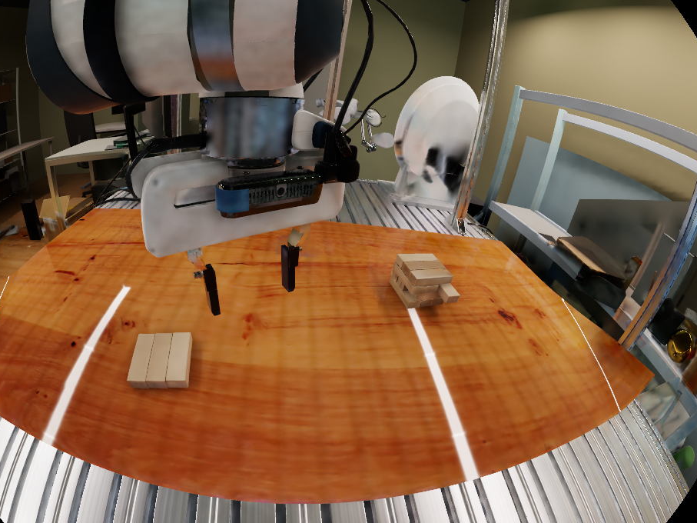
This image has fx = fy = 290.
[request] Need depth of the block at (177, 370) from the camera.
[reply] 27.1 centimetres
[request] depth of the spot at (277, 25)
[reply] 8.7 centimetres
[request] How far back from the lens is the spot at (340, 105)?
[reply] 91.7 centimetres
